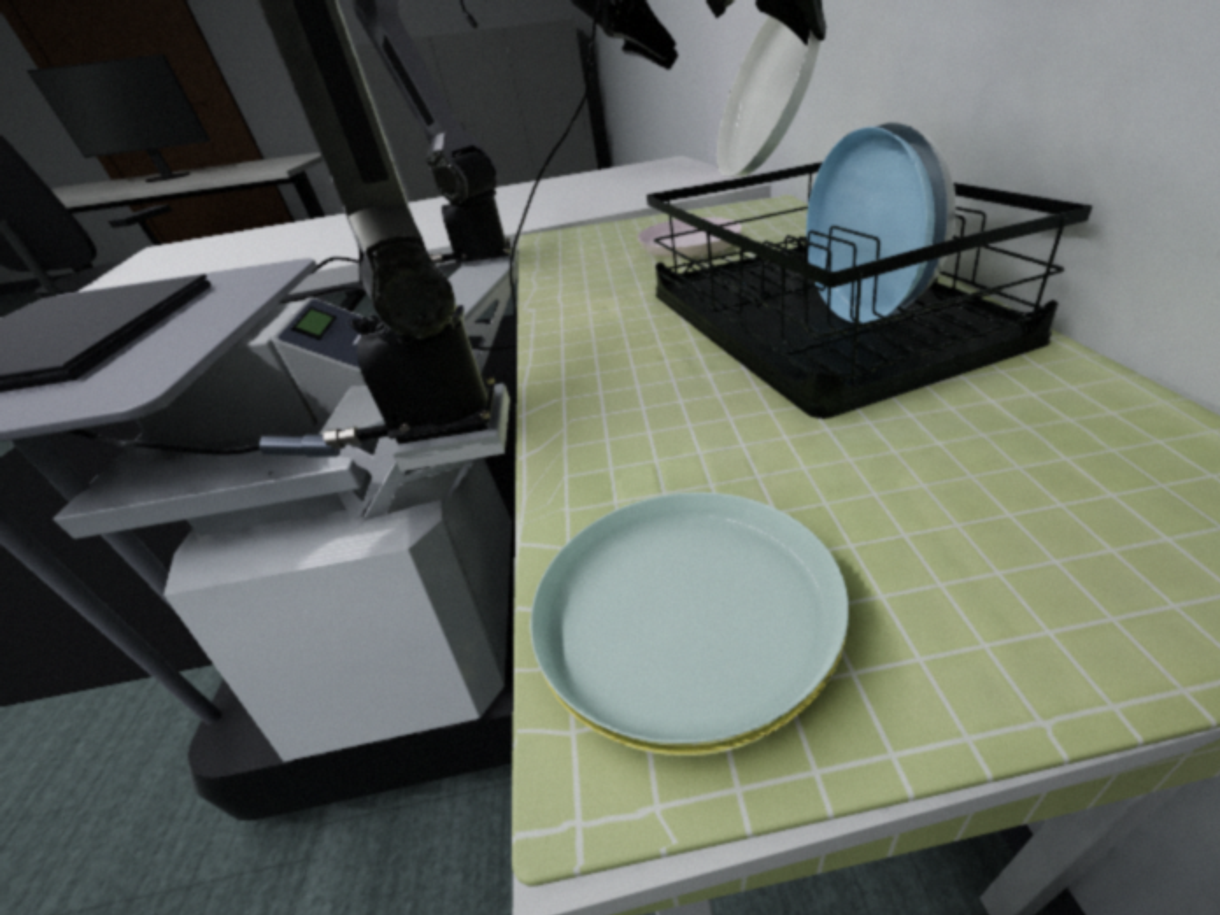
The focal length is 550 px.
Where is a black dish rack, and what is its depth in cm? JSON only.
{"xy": [800, 267], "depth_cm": 46.7}
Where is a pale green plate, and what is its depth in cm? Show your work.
Location: (647, 598)
Edges: (531, 619), (847, 619)
Apparent span = 847 - 531 = 316 px
Physical span ≈ 18.3 cm
Depth = focal length · physical span / apparent span = 550 · 18.3 / 316 = 31.9 cm
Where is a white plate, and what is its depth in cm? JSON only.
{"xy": [780, 85], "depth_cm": 61.6}
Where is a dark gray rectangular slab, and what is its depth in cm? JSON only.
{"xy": [72, 323], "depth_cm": 69.2}
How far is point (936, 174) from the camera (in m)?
0.53
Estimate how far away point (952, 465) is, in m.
0.44
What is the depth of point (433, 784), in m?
1.04
